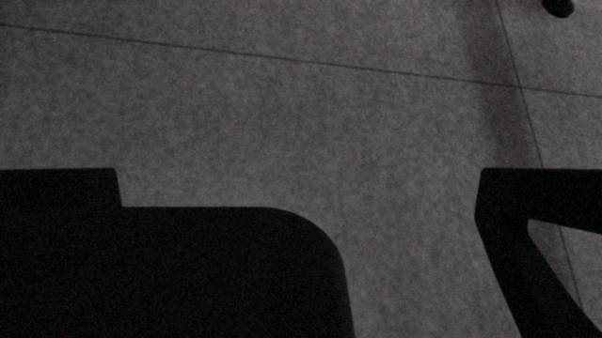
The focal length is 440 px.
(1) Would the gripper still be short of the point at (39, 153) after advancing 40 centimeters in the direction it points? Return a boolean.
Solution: False
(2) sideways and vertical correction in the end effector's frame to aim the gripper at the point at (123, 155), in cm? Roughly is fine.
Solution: Left 15 centimeters, down 8 centimeters.
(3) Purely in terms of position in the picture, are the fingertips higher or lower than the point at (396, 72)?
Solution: Lower.
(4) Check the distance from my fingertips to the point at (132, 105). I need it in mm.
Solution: About 317 millimeters.
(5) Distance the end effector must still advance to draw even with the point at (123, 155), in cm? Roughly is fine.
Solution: About 24 centimeters.
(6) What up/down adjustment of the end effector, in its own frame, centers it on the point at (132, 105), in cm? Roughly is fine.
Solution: Down 5 centimeters.
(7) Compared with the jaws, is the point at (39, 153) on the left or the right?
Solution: Left.
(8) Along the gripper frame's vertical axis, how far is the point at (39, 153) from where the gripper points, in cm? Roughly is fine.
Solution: Down 7 centimeters.
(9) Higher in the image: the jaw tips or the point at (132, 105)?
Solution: The point at (132, 105).
